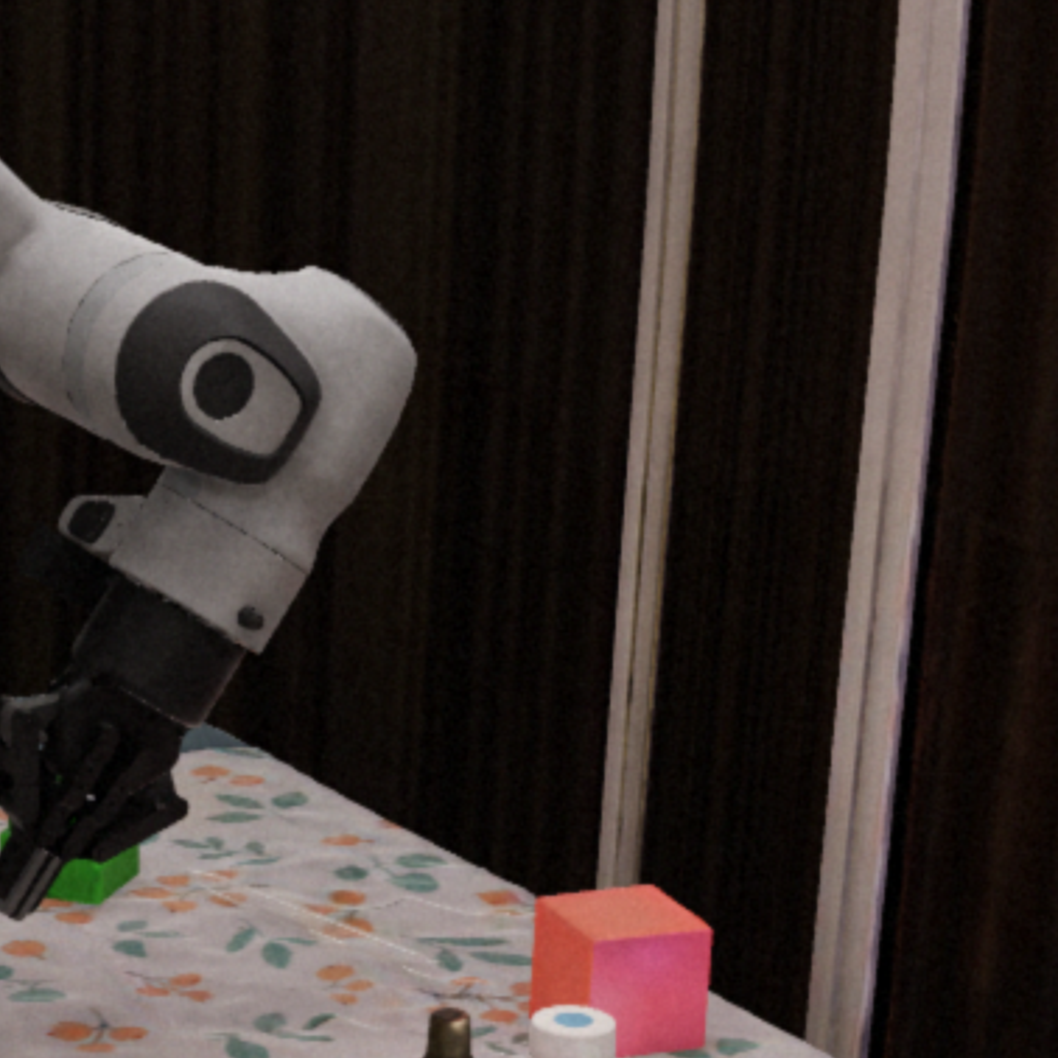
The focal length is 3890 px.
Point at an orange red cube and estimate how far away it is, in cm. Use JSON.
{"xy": [586, 961], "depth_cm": 203.5}
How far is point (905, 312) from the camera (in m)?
2.207
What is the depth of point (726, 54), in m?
2.560
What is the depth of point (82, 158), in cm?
260.8
